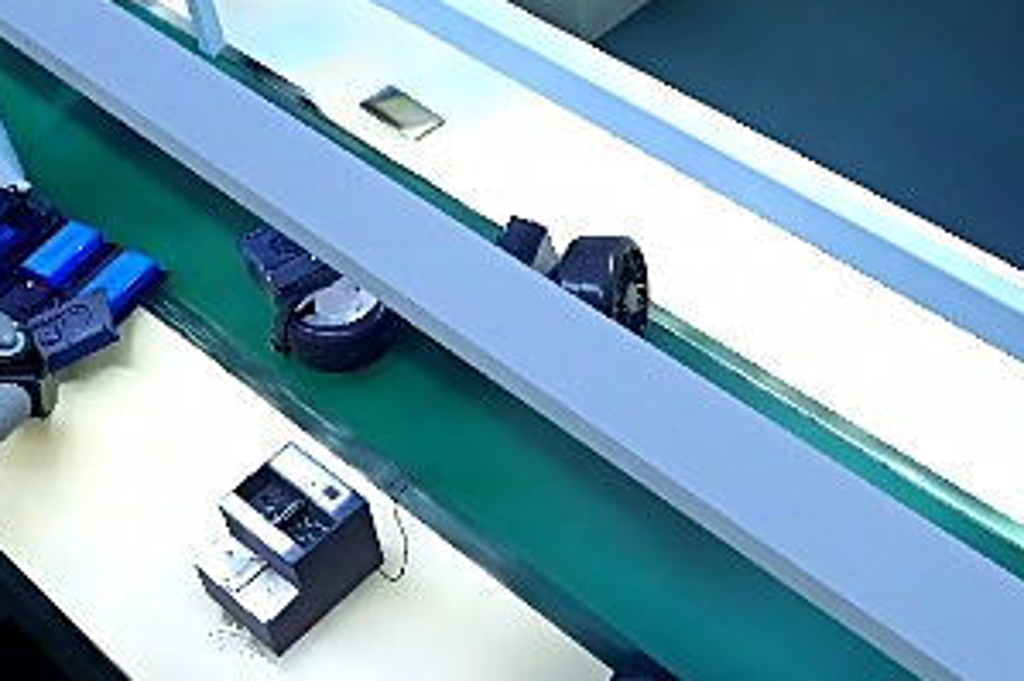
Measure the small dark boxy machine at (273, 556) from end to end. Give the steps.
Actual size ≈ 20.4 cm
Edges: (219, 605), (351, 486)
Apparent size = √((351 − 219)² + (605 − 486)²) = 178 px
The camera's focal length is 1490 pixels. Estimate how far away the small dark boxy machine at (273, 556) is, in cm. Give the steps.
Distance from the camera = focal length × actual size / apparent size = 1490 × 20.4 / 178 = 170.8 cm
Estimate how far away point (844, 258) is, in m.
1.505
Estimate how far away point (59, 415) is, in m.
1.908
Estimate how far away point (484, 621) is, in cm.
167.3
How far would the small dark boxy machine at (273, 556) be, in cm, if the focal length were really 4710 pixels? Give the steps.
Distance from the camera = focal length × actual size / apparent size = 4710 × 20.4 / 178 = 539.8 cm
